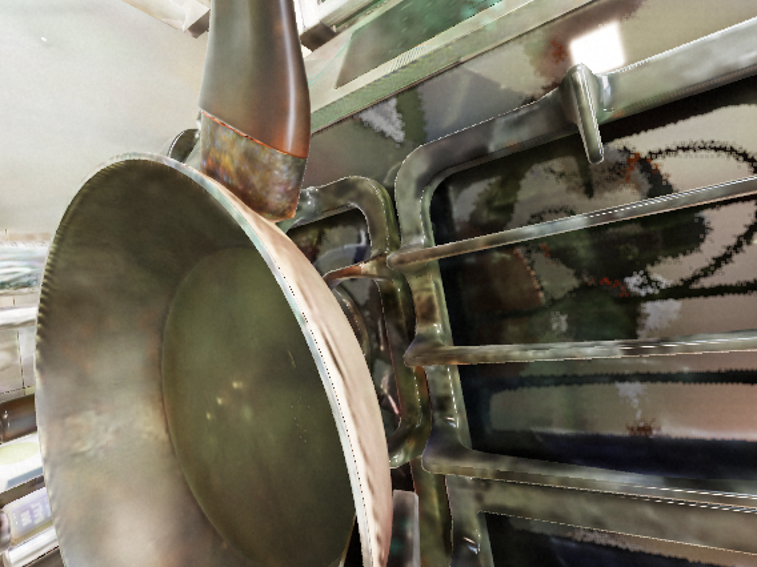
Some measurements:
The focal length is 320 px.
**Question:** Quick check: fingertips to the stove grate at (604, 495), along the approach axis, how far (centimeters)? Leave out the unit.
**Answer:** 5.7

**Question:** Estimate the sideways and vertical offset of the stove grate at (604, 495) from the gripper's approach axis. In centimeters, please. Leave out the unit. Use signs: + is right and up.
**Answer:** [9.2, -4.1]

